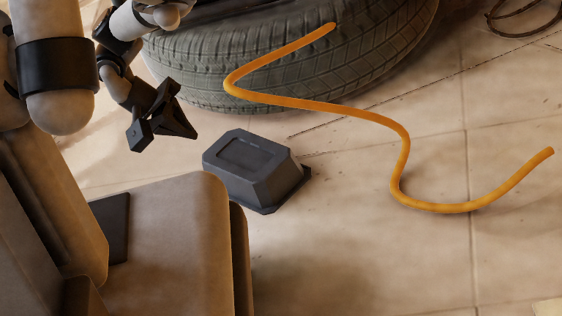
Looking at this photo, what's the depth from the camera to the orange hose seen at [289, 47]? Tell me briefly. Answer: Its depth is about 201 centimetres.
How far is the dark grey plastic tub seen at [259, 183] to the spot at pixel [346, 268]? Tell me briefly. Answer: That's roughly 23 centimetres.
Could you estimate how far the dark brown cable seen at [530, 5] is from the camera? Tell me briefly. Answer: Its depth is about 225 centimetres.
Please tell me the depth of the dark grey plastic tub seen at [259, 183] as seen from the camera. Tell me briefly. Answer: Around 201 centimetres.
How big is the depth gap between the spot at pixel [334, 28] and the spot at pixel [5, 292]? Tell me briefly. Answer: Something like 63 centimetres.
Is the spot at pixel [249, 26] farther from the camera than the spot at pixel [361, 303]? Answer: yes
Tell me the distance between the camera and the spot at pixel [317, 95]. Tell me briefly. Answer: The camera is 216 centimetres from the spot at pixel [317, 95].
